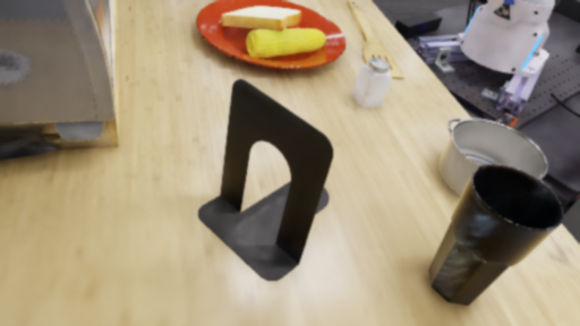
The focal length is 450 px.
**Question:** What is the Euclidean distance between the black bookend at pixel [261, 234] and the black cup at pixel [513, 228]?
**Answer:** Estimated: 23.5 centimetres.

**Question:** Give an estimate of the distance between the white bread slice at pixel [271, 22] and the yellow toy corn cob at pixel [261, 37].
**Answer:** Roughly 3.5 centimetres.

**Question:** Does the wooden slotted spatula at pixel [375, 46] appear closer to the camera than the small white bottle at pixel [377, 73] in this picture?
**Answer:** No.

**Question:** Please report the distance between the lens and the black bookend at pixel [261, 234].
**Answer:** Approximately 46.4 centimetres.

